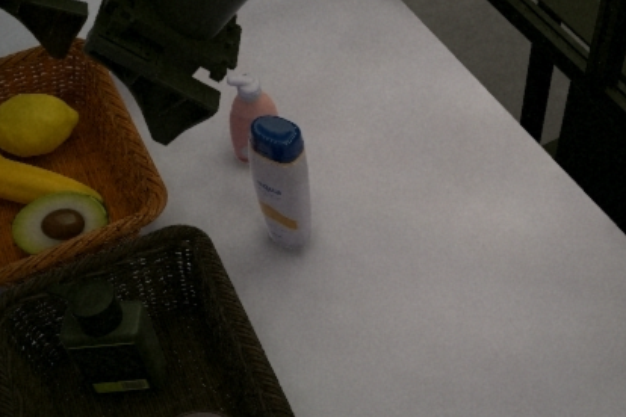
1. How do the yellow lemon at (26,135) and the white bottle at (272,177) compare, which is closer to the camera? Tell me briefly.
The white bottle, by the look of it.
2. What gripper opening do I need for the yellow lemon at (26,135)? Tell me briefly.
2.8 in, roughly.
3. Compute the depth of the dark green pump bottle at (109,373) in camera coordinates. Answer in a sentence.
It's about 27.0 in away.
